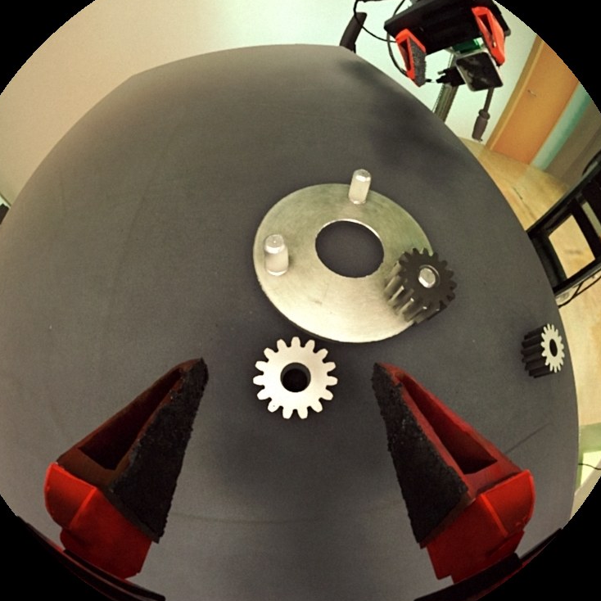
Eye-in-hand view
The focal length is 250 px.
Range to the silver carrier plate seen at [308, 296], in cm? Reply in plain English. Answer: The range from the camera to the silver carrier plate seen at [308, 296] is 15.3cm.
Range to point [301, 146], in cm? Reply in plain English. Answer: In this image, the depth of point [301, 146] is roughly 23.1cm.
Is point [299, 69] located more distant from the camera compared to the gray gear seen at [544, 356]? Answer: yes
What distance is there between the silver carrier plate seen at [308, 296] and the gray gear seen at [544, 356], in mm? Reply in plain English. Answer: As the crow flies, the silver carrier plate seen at [308, 296] to the gray gear seen at [544, 356] is 198mm.
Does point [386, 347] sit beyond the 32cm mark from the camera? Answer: no
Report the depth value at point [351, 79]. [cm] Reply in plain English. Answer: Point [351, 79] has a depth from the camera of 35.8cm.
